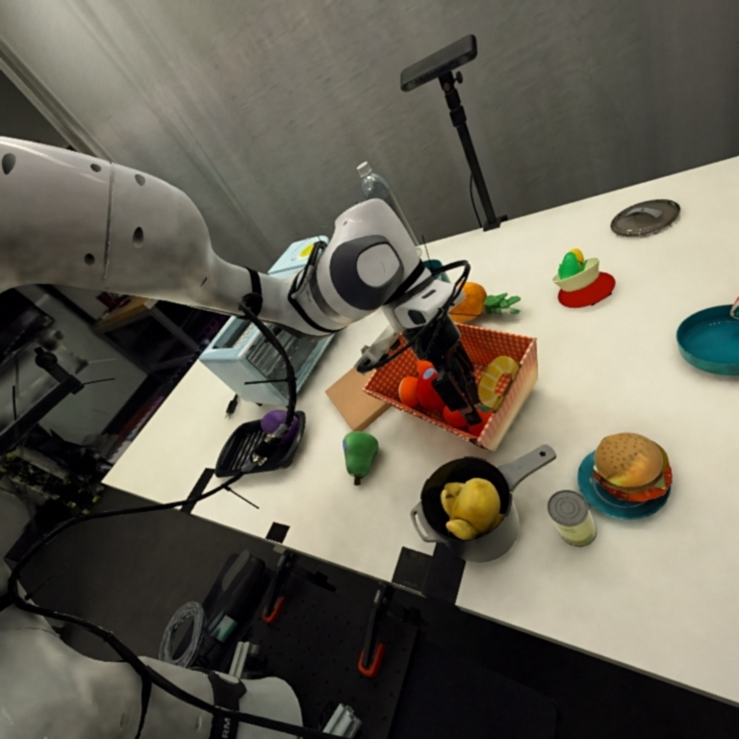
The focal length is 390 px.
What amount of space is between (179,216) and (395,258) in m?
0.249

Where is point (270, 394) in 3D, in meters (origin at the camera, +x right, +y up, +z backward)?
(-0.229, -0.057, -0.915)

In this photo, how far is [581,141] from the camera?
1.262m

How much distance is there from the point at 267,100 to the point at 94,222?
1.423 m

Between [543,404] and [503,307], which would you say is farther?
[503,307]

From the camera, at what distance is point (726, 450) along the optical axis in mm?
461

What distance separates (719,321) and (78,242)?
0.771 meters

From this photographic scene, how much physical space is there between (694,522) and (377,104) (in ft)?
4.673

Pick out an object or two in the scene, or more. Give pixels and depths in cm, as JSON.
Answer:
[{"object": "toy saucepan", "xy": [494, 544], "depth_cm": 47.2}, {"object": "small cream bowl", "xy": [587, 274], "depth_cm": 69.1}, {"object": "dark grey pot lid", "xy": [649, 218], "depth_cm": 75.8}, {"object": "small tin can", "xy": [573, 523], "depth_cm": 43.7}, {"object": "toy hamburger", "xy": [640, 469], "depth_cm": 43.7}]

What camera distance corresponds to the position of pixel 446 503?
486mm

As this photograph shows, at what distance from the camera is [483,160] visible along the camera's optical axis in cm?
135.6

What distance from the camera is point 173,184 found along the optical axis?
188.2cm

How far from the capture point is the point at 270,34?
1.274 metres

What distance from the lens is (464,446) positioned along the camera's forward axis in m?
0.649

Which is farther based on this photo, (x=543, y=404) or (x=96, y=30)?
(x=96, y=30)

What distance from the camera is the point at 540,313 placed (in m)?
0.761

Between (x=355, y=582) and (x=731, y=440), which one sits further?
(x=355, y=582)

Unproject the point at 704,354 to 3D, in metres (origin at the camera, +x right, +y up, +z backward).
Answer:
(0.464, 0.021, -0.545)
